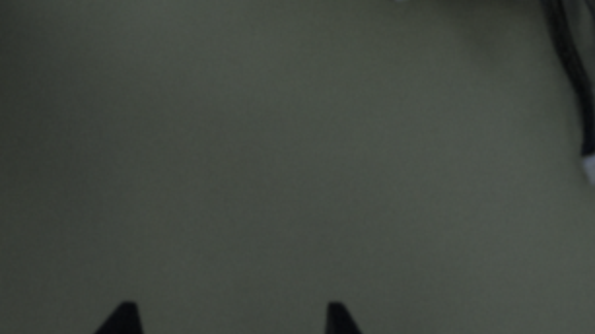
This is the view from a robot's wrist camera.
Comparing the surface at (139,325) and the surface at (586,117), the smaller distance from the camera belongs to the surface at (139,325).
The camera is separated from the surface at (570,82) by 24.2 centimetres.
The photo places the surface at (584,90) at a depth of 23.9 centimetres.
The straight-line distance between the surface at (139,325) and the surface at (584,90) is 19.9 centimetres.
